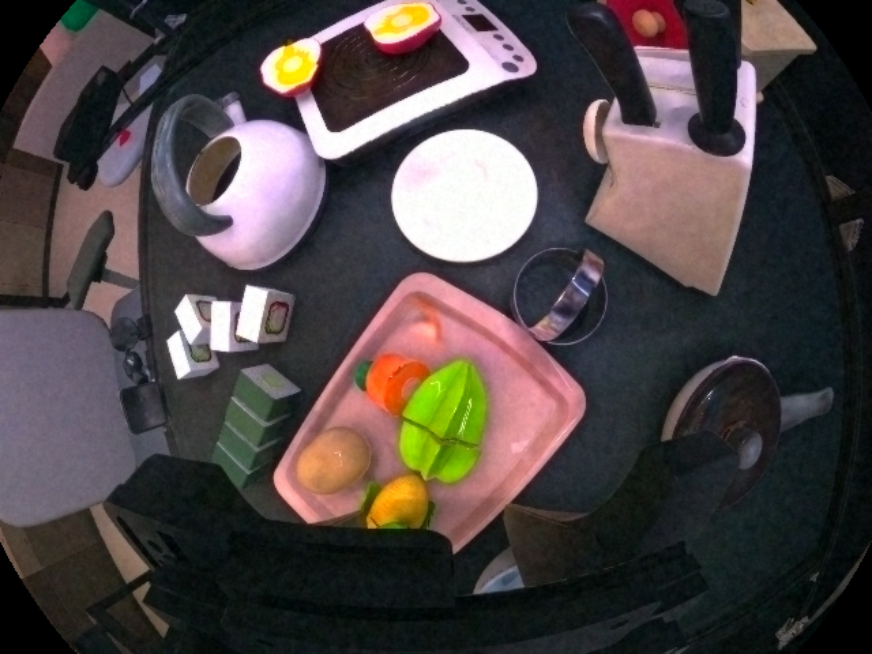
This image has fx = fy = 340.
end effector tip to the halved toy food located at (304, 60) distance: 30.8 cm.
pre-approach TCP alignment for the white kettle located at (250, 188): Left 11.5 cm, up 15.8 cm.
the white kettle located at (250, 188) ahead of fingertips along the approach axis: 9.6 cm.
the white round dish located at (476, 177) gripper-relative location: Right 3.4 cm, up 16.1 cm, forward 13.1 cm.
the toy egg left or right of hand: Left.
fingertip offset to the spot at (545, 224): Right 8.0 cm, up 13.0 cm, forward 11.5 cm.
the spot at (420, 455) side-to-side offset relative to the gripper: Left 0.7 cm.
